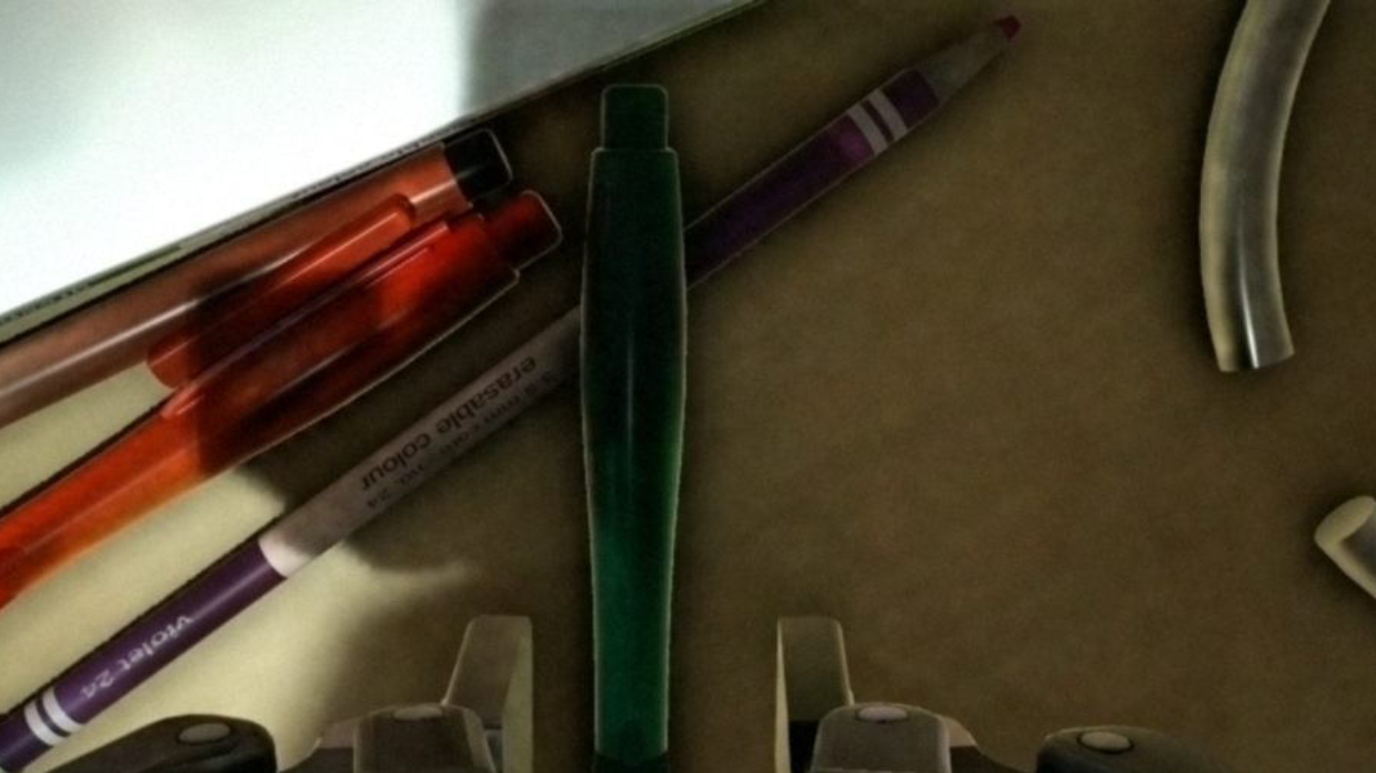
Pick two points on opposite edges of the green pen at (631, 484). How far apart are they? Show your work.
True size ≈ 1.2 cm
Opposite edges: (587, 484), (678, 484)
Size in pixels = 678 - 587 = 91 px
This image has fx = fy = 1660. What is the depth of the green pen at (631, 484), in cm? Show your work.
Depth = focal length * true size / size in pixels = 1660 * 1.2 / 91 = 21.9 cm
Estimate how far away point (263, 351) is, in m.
0.212
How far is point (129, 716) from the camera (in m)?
0.230
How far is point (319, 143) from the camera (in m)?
0.197
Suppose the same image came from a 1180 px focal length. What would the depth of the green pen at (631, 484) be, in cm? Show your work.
Depth = focal length * true size / size in pixels = 1180 * 1.2 / 91 = 15.6 cm
